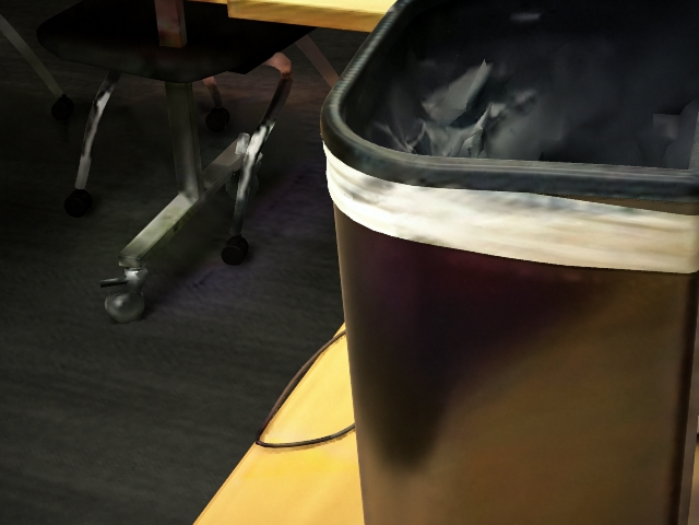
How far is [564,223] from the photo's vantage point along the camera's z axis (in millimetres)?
692

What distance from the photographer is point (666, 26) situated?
93.1cm

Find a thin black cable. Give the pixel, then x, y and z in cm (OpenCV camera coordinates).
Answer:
(260, 432), at (-7.4, 14.2, 118.1)

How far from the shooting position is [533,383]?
2.463 feet

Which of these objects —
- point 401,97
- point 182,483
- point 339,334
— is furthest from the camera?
point 182,483

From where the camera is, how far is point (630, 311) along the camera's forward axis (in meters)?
0.71

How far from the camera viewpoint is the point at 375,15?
6.542ft

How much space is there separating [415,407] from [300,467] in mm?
380

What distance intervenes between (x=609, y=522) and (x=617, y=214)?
199mm

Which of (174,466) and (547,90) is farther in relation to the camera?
(174,466)

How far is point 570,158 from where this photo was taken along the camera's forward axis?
0.97m

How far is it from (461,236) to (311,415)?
52.4 centimetres

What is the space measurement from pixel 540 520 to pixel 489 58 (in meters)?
0.33

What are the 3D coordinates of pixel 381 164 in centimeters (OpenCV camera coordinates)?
(1.6, -4.9, 70.8)

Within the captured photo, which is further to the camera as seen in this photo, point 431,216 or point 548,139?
point 548,139

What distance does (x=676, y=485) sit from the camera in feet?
2.50

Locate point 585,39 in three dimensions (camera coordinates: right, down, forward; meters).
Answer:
(0.159, -0.149, 0.950)

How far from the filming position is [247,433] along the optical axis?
239.9 cm
